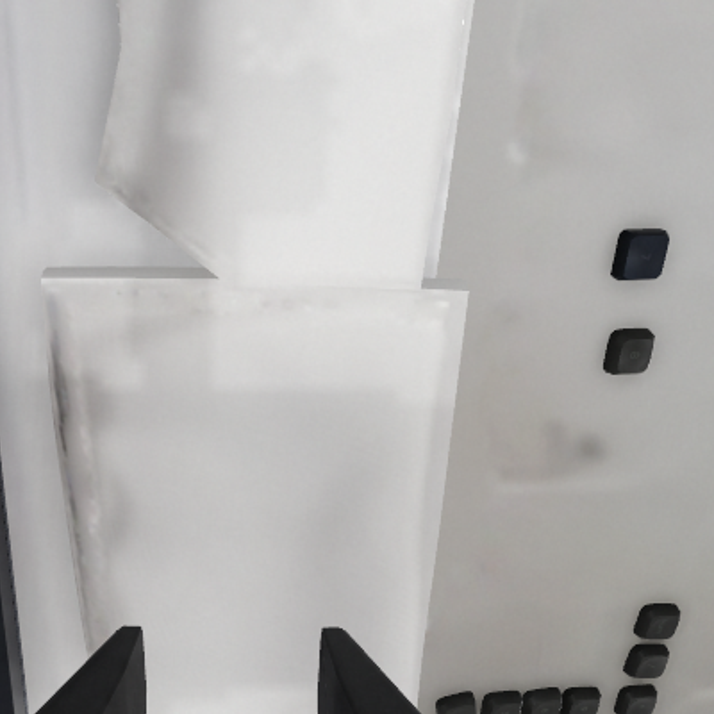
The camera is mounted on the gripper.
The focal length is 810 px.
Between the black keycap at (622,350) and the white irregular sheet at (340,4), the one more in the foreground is the white irregular sheet.
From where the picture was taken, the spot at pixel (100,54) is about 4.9 inches away.
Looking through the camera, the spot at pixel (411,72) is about 4.9 inches away.
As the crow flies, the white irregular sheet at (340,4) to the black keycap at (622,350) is 9.5 inches.
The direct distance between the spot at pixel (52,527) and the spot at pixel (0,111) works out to 3.0 inches.
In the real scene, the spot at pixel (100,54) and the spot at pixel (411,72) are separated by 1.9 inches, point to point.
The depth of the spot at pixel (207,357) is 5.3 inches.
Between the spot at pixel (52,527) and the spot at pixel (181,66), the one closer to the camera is the spot at pixel (181,66).
